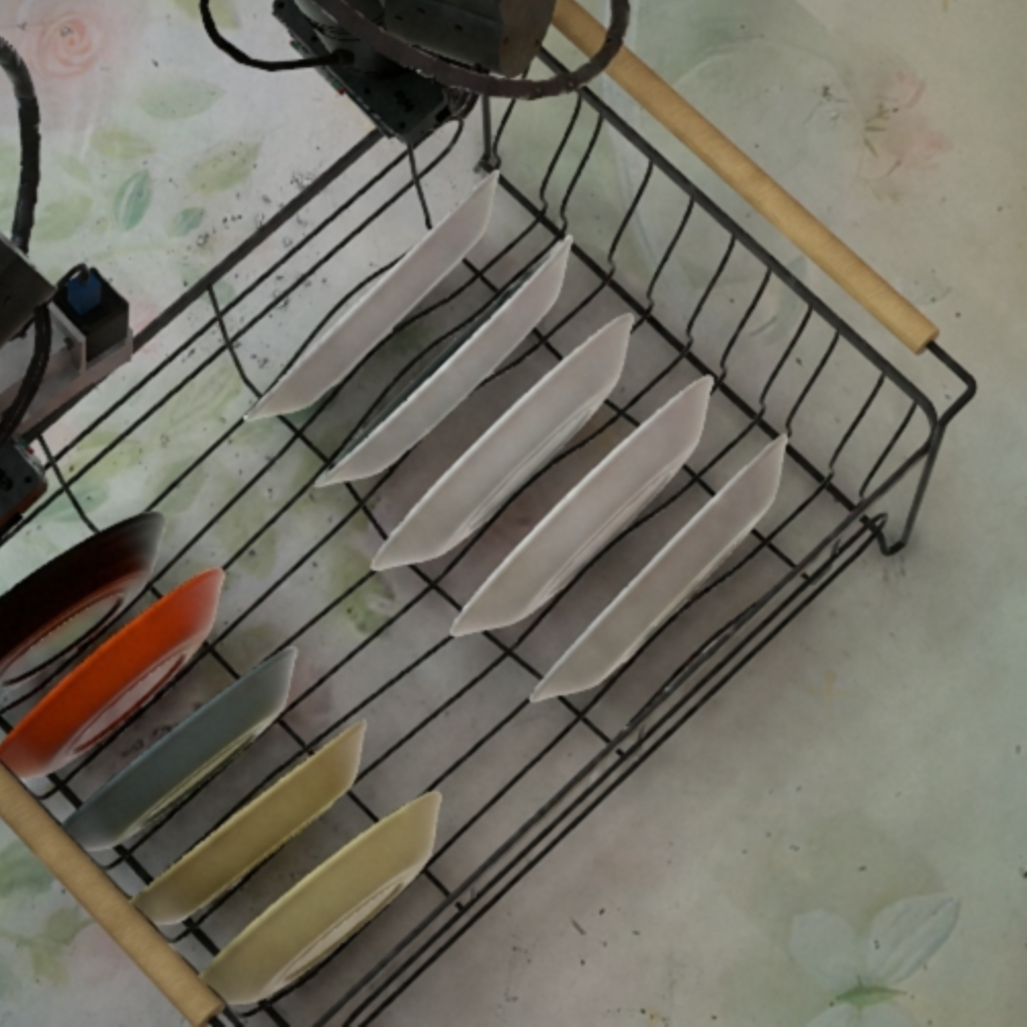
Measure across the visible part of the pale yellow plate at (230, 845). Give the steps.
Physical span ≈ 12.6 cm
Opposite edges: (149, 916), (362, 748)
Span in pixels = √((362 − 149)² + (916 − 748)²) = 271 px
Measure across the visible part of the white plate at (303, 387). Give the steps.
Physical span ≈ 15.3 cm
Opposite edges: (275, 415), (492, 197)
Span in pixels = √((492 − 275)² + (415 − 197)²) = 308 px
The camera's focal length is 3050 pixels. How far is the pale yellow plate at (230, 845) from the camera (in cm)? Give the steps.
Depth = focal length × physical span ÷ span in pixels = 3050 × 12.6 ÷ 271 = 141.8 cm
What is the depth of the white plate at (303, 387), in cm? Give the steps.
Depth = focal length × physical span ÷ span in pixels = 3050 × 15.3 ÷ 308 = 151.5 cm
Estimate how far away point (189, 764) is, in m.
1.41
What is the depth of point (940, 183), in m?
1.65
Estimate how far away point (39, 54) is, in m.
1.70
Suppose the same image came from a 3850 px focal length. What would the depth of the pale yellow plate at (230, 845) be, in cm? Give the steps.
Depth = focal length × physical span ÷ span in pixels = 3850 × 12.6 ÷ 271 = 179.0 cm
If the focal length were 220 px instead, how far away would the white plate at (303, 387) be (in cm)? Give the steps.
Depth = focal length × physical span ÷ span in pixels = 220 × 15.3 ÷ 308 = 10.9 cm
